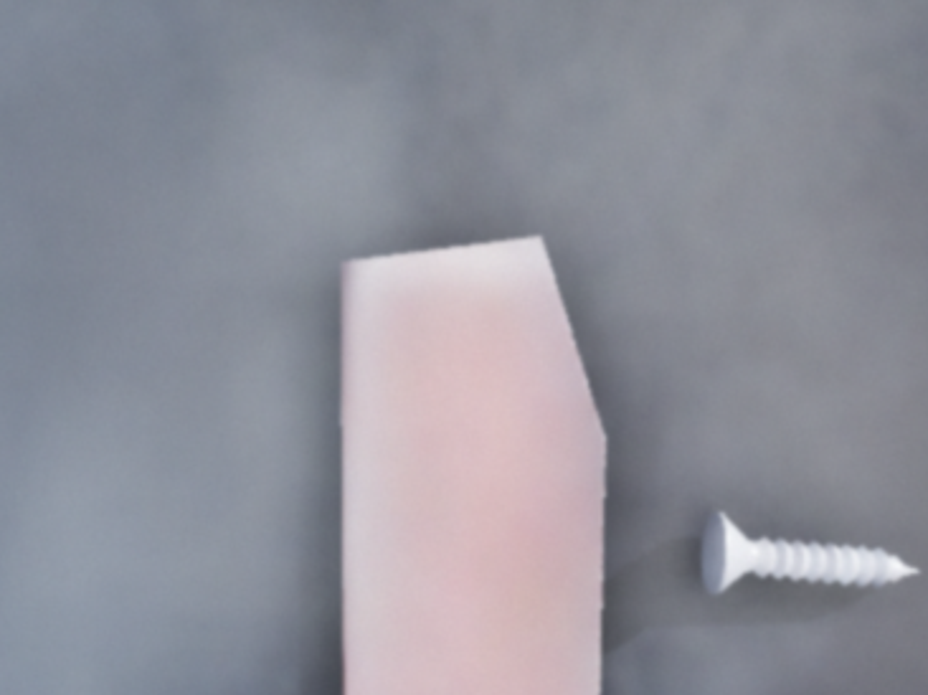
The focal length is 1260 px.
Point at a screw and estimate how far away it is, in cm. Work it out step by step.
Pixel: (723, 569)
Opposite edges: (702, 552), (884, 552)
Span in the image = 884 - 702 = 182 px
True span ≈ 1.7 cm
Depth = focal length * true span / span in the image = 1260 * 1.7 / 182 = 11.8 cm
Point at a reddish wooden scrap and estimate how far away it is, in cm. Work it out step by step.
Pixel: (442, 574)
Opposite edges: (342, 656), (600, 656)
Span in the image = 600 - 342 = 258 px
True span ≈ 2.5 cm
Depth = focal length * true span / span in the image = 1260 * 2.5 / 258 = 12.2 cm
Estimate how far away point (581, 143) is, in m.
0.126
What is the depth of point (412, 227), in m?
0.126
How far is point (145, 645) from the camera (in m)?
0.123
